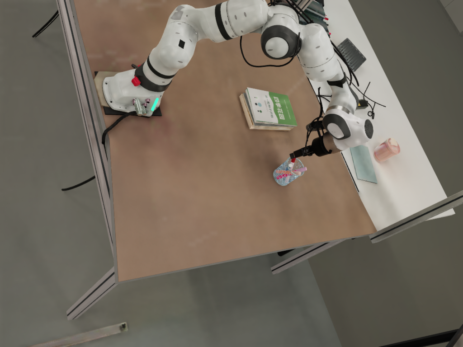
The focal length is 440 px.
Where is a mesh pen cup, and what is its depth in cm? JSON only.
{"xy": [281, 183], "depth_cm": 187.9}
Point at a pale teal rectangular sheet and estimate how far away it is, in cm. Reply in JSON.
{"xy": [361, 152], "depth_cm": 229.6}
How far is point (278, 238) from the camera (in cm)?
173.1
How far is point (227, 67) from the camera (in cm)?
204.9
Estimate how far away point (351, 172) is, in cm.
217.9
